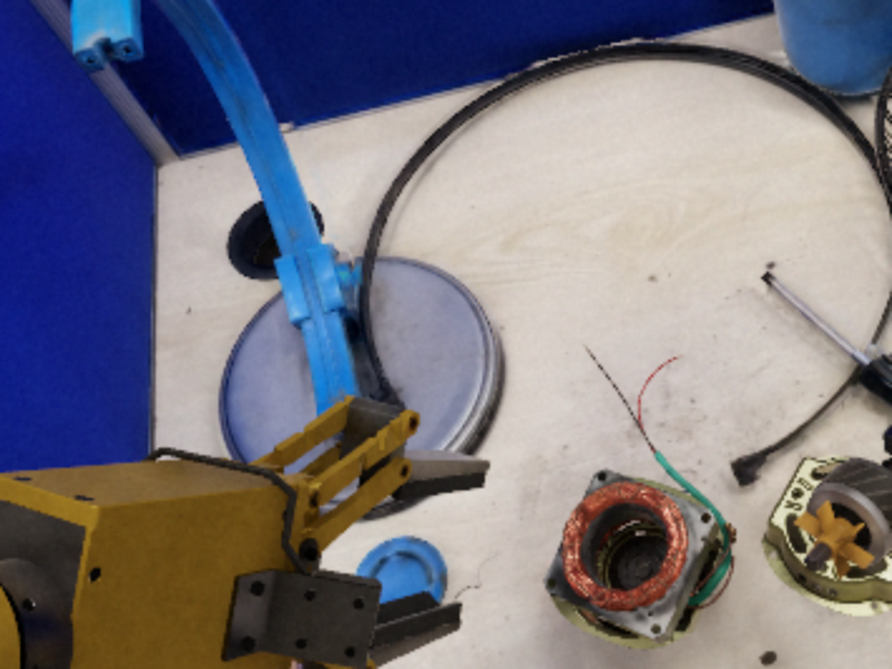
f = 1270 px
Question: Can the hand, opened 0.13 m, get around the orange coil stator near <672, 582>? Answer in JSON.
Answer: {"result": true}

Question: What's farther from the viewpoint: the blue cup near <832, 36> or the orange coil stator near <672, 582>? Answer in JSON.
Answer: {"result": "blue cup"}

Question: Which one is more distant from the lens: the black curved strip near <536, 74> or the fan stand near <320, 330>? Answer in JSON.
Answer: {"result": "black curved strip"}

